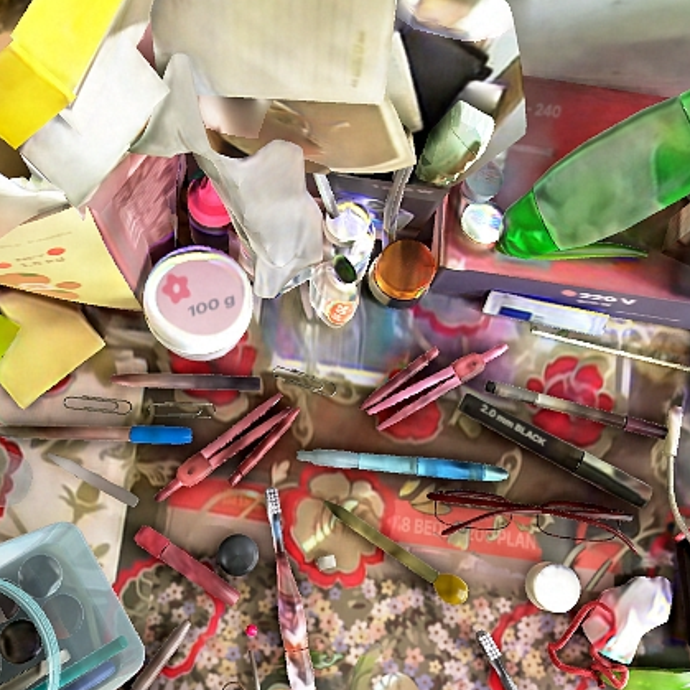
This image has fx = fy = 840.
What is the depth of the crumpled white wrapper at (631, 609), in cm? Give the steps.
Actual size ~ 6.5 cm
Edge pixels: (596, 650), (661, 576)
Apparent size = sqrt((661 - 596)**2 + (650 - 576)**2) = 98 px
Distance from the camera = focal length * actual size / apparent size = 840 * 6.5 / 98 = 55.7 cm
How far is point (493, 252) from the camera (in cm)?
55.2
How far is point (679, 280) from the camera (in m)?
0.553
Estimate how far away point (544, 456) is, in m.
0.560
